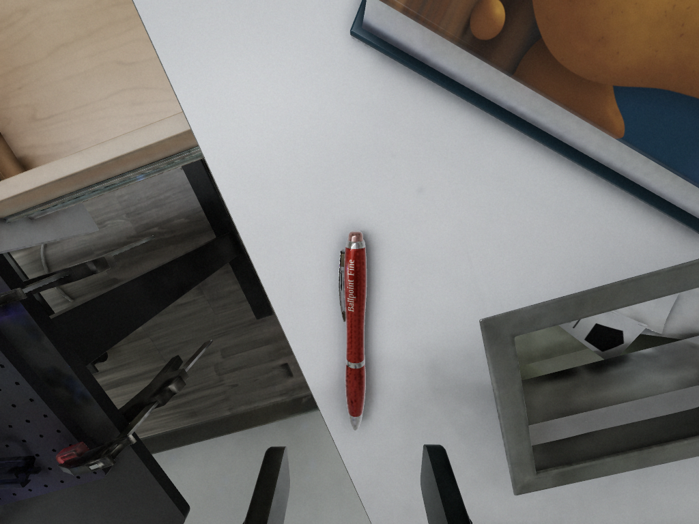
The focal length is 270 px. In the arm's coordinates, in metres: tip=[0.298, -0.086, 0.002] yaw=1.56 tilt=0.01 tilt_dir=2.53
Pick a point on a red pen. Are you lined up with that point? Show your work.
Red pen: at (355, 357)
Going straight down, the gripper lands at: (352, 347)
Offset right in the image ~ 0.002 m
Offset up in the image ~ -0.006 m
Image right, in the arm's axes = (cos(yaw), sin(yaw)) = (cos(1.56), sin(1.56)) = (0.011, 1.000)
Image up, in the arm's axes = (-sin(yaw), cos(yaw)) = (-1.000, 0.011)
Move = offset right * image right + offset up * image up = 0.002 * (0.011, 1.000) + (-0.006) * (-1.000, 0.011) = (0.006, 0.002) m
Target = tip + move = (0.298, -0.086) + (0.006, 0.002) = (0.304, -0.084) m
Length of the move = sqrt(0.006**2 + 0.002**2) = 0.006 m
Lined up (within 0.02 m)? 0.006 < 0.02, so yes
